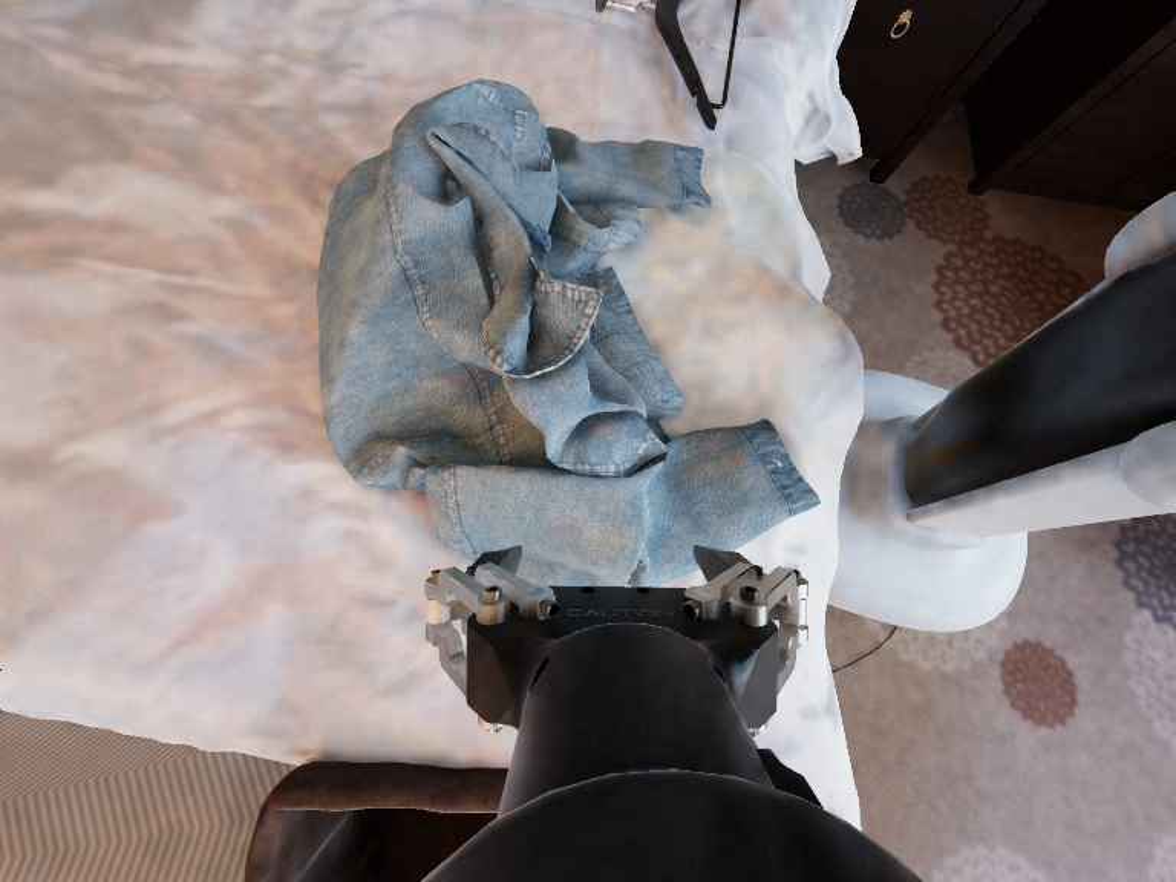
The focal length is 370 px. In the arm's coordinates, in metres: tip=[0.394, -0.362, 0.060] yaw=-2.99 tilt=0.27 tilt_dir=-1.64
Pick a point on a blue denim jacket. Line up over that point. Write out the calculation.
Blue denim jacket: at (539, 345)
Going straight down, the gripper lands at: (598, 541)
Offset right in the image ≈ -0.047 m
Offset up in the image ≈ 0.146 m
Image right, in the arm's axes = (cos(yaw), sin(yaw)) = (cos(-2.99), sin(-2.99)) = (-0.989, -0.151)
Image up, in the arm's axes = (-sin(yaw), cos(yaw)) = (0.151, -0.989)
Move = offset right * image right + offset up * image up = -0.047 * (-0.989, -0.151) + 0.146 * (0.151, -0.989) = (0.069, -0.137) m
Target = tip + move = (0.394, -0.362) + (0.069, -0.137) = (0.463, -0.499) m
Length of the move = sqrt(0.069^2 + (-0.137)^2) = 0.153 m
Lined up already (within 0.02 m)? 0.153 >= 0.02, so no
